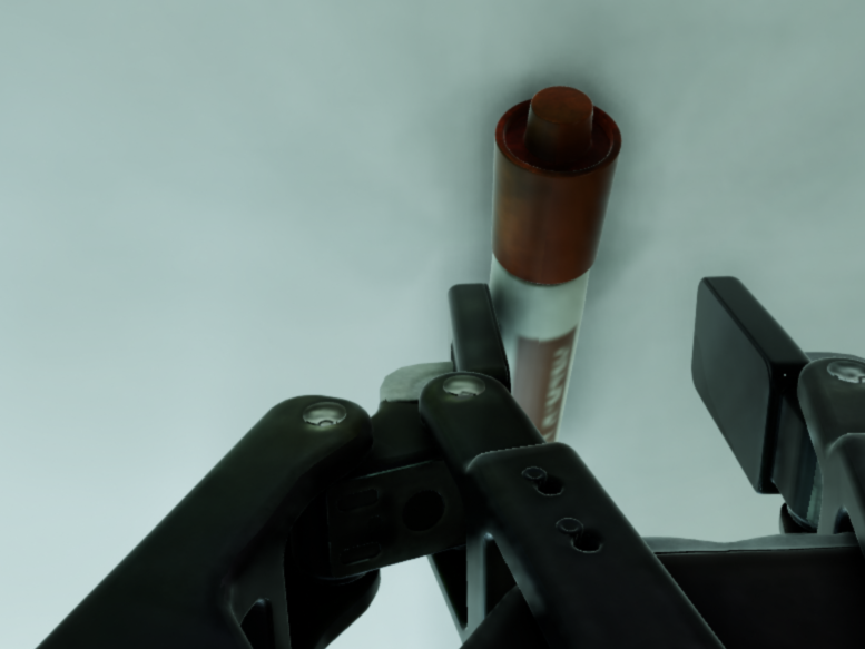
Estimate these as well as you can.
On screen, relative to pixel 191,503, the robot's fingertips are higher.
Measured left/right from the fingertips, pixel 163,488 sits 0.10 meters to the left.
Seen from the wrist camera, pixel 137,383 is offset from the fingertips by 0.09 meters to the left.
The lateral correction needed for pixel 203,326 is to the left.
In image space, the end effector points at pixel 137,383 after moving down.
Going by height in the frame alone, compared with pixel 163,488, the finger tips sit higher.
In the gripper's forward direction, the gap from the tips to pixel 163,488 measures 0.04 meters.
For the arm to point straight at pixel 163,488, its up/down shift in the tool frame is 0.07 meters down.
